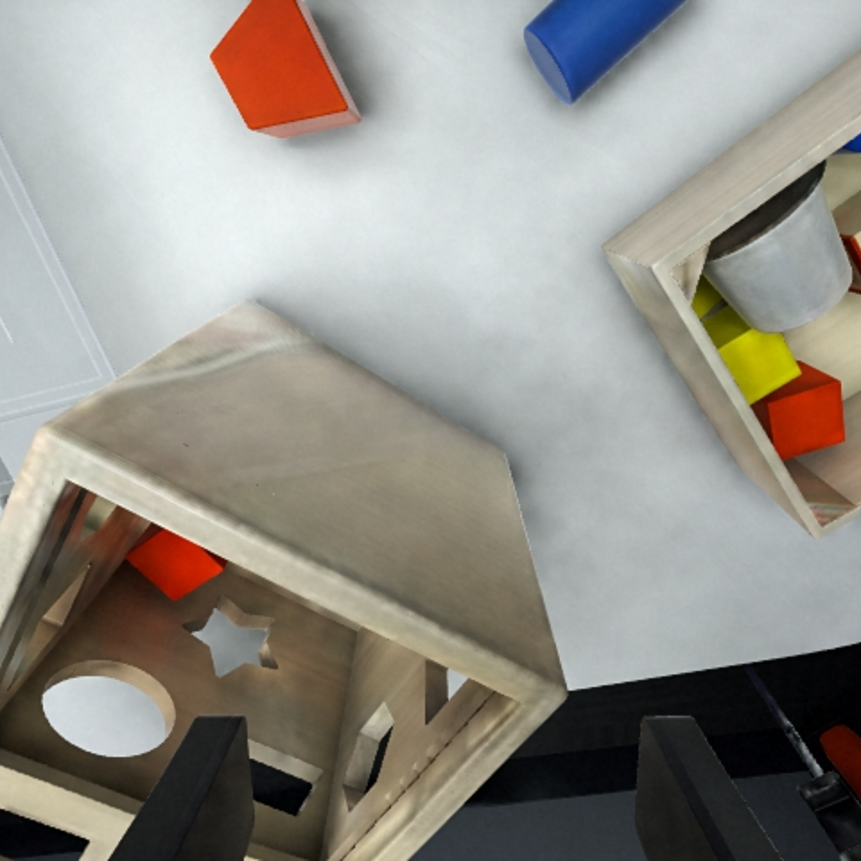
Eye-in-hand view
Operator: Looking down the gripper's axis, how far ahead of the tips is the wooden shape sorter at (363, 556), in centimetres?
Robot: 5.1 cm
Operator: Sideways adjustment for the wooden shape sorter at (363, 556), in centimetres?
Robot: left by 1.9 cm
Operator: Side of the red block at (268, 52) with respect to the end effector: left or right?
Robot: left
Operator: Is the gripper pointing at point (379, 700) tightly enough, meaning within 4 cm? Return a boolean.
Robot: false
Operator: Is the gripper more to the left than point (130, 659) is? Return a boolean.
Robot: false
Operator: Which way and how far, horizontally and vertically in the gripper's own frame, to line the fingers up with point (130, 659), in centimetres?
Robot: left by 12.1 cm, down by 6.6 cm
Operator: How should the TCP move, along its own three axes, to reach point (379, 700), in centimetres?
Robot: left by 2.4 cm, down by 8.7 cm, forward by 12.4 cm
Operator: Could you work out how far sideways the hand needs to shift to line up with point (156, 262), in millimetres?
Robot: left by 118 mm
